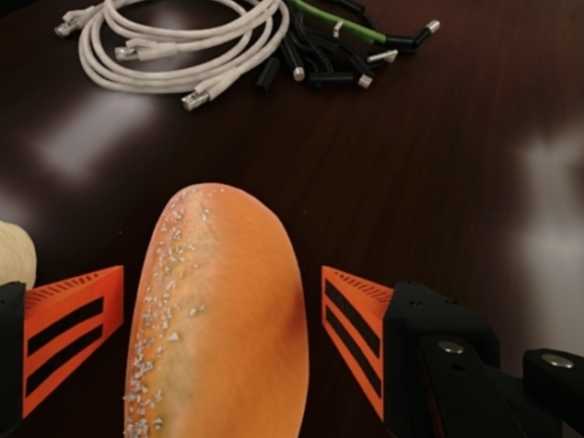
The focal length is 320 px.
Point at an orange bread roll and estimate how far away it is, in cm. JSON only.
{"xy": [246, 374], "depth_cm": 10.3}
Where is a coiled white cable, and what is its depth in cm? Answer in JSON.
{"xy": [153, 47], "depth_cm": 26.1}
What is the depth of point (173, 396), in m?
0.09
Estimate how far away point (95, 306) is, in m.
0.12
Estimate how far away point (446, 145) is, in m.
0.25
